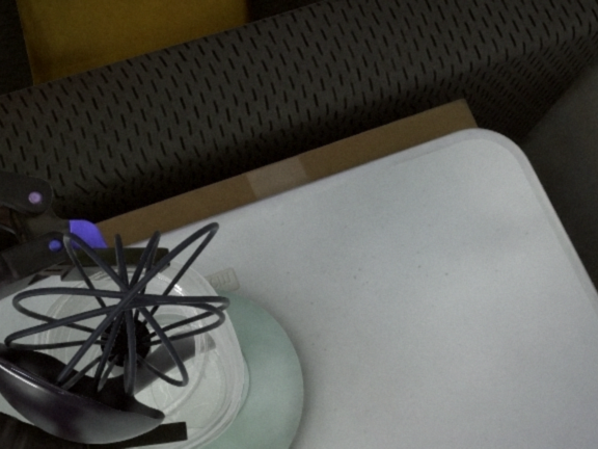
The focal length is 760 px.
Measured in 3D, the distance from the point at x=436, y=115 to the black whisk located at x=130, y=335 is 20.9 inches.
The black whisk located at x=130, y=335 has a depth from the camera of 7.8 inches.
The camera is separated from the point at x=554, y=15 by 29.2 inches.
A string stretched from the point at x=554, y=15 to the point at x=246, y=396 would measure 19.3 inches.
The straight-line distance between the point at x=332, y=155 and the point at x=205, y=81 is 5.4 inches.
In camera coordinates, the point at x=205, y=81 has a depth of 27.3 inches.
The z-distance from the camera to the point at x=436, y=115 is 27.0 inches.
